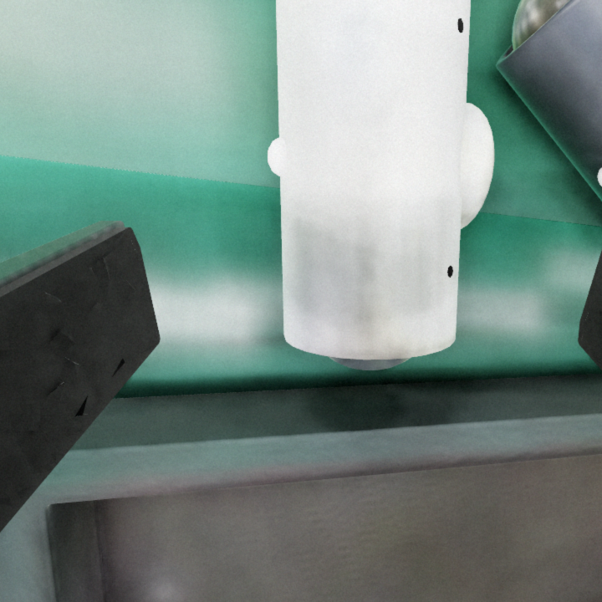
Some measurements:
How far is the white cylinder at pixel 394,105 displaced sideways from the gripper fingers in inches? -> right 0.2 inches
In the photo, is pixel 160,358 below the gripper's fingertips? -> yes
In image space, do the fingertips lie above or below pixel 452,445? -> above
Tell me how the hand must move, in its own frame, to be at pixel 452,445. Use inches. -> right 1.1 inches, down 2.6 inches and forward 0.9 inches
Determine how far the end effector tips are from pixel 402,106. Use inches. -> 1.8 inches
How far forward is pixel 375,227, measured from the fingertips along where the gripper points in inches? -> 0.9 inches
